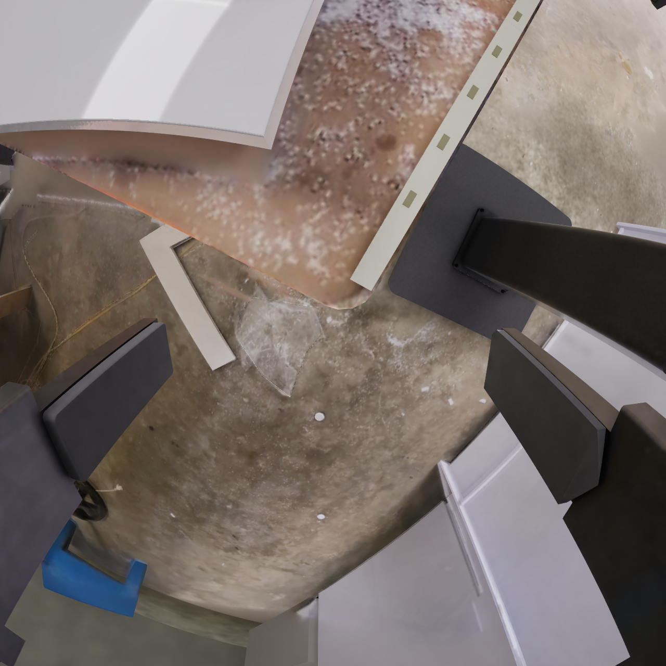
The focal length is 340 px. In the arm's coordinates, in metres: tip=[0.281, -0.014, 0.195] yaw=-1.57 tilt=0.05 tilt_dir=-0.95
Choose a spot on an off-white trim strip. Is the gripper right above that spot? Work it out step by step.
Off-white trim strip: pixel (478, 80)
Where the gripper would land: (325, 273)
Gap right in the picture ~ 0.080 m
Gap up in the picture ~ 0.115 m
Picture right, in the arm's axes = (cos(yaw), sin(yaw)) = (cos(-1.57), sin(-1.57)) = (0.001, -1.000)
Picture up, in the arm's axes = (-sin(yaw), cos(yaw)) = (1.000, 0.001)
Move = gap right * picture right + gap up * picture up = 0.080 * (0.001, -1.000) + 0.115 * (1.000, 0.001) = (0.115, -0.080) m
New position = tip + move = (0.281, -0.014) + (0.115, -0.080) = (0.396, -0.094) m
Length of the move = sqrt(0.115**2 + (-0.080)**2) = 0.140 m
Lined up (within 0.02 m)? 0.140 >= 0.02, so no
